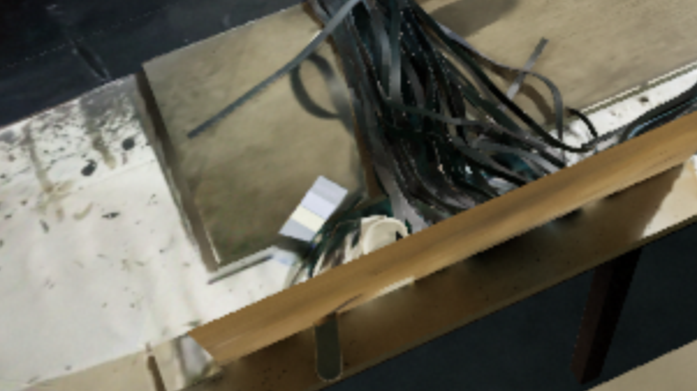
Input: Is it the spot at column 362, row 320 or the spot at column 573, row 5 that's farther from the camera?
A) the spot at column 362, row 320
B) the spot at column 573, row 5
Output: B
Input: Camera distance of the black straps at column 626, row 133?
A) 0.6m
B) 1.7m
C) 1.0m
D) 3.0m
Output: B
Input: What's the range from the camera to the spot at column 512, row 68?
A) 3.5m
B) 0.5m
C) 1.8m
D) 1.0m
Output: C
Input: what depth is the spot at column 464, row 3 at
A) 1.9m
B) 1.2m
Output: A
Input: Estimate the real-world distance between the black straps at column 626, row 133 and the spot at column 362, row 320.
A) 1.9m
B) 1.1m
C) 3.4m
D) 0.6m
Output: D
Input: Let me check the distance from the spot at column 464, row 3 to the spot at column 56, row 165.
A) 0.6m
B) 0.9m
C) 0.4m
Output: B
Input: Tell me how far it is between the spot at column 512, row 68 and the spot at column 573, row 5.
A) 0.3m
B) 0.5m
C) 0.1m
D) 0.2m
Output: D
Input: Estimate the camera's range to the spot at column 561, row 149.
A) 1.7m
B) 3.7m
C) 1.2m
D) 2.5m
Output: A
